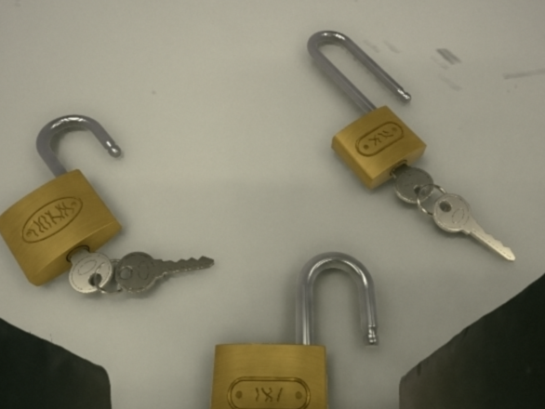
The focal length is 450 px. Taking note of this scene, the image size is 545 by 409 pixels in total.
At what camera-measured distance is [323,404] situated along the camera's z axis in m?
0.143

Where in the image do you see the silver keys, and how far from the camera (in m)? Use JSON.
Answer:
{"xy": [91, 267], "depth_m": 0.170}

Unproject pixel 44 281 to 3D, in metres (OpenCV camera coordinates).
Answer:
(-0.084, 0.028, 0.171)

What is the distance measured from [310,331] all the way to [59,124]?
0.139m

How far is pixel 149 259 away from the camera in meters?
0.172

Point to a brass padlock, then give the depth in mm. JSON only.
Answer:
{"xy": [277, 381], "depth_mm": 144}

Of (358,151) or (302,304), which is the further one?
(358,151)

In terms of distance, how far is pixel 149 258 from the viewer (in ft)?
0.563

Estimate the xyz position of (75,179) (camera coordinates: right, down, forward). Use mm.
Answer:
(-78, -10, 182)

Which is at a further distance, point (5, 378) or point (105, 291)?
point (105, 291)

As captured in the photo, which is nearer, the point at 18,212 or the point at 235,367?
the point at 235,367

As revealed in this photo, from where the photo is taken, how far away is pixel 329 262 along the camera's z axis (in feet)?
0.547

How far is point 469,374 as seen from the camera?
63 mm

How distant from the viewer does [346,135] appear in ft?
0.612

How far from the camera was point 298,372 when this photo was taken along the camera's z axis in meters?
0.145

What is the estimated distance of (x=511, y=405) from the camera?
5.3cm

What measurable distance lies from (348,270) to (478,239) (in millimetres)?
52

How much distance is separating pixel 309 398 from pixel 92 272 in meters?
0.089

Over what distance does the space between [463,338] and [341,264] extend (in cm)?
10.2
